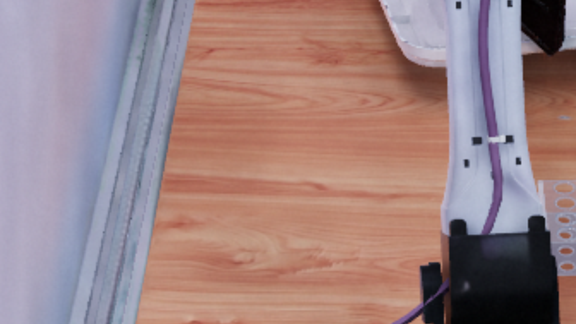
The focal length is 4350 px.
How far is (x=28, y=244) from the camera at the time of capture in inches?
114.51

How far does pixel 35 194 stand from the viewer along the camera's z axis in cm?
293.2

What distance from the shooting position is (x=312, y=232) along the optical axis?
309.0cm

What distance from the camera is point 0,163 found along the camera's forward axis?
9.092ft

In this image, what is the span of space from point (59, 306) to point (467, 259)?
1.313ft

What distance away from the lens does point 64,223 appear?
3084mm

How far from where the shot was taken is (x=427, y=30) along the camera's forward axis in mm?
3207

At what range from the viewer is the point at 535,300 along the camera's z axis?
2793 mm

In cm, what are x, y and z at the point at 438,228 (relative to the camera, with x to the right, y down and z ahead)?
(10.7, 4.8, 309.1)

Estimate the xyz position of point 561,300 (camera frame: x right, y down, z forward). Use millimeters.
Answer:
(190, 96, 3017)

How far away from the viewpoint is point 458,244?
2787mm

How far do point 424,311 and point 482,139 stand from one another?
0.385ft

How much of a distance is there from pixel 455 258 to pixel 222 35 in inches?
22.16

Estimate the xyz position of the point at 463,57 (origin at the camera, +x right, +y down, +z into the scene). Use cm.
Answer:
(11.3, -6.7, 278.7)

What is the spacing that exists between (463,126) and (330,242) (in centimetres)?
31.2

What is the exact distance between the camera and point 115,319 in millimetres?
3044
